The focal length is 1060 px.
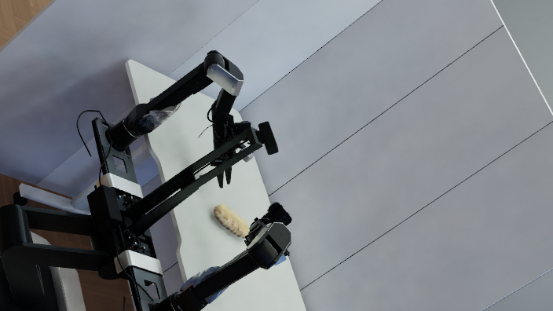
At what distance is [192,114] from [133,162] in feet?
1.126

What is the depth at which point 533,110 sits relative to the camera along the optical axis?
3285 mm

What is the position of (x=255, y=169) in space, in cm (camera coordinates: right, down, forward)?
(-7.7, 5.1, 392.7)

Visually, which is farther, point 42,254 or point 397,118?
point 397,118

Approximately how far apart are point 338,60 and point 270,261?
1.208 metres

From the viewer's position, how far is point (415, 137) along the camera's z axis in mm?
3538

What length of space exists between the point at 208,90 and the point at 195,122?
0.737 ft

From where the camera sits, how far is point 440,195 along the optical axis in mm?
3411

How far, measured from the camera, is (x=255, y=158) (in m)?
3.981

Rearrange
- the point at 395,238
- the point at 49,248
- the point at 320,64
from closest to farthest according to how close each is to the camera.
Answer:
the point at 49,248 < the point at 395,238 < the point at 320,64

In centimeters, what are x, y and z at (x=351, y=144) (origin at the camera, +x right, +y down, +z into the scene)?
(26.1, -4.0, 370.6)

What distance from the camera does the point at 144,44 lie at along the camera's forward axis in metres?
3.651

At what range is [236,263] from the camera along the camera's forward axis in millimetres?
2908

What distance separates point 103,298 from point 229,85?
118.8 cm

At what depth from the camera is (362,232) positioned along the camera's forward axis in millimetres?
3566

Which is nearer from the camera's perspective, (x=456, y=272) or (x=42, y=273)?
(x=456, y=272)

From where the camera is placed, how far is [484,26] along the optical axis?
3495mm

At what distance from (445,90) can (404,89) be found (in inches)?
6.61

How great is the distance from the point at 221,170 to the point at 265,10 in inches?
30.92

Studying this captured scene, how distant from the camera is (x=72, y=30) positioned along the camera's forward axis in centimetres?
349.7

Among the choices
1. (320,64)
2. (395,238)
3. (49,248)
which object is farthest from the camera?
(320,64)

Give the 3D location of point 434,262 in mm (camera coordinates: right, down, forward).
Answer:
(499, 338, 3354)

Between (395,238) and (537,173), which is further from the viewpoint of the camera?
(395,238)
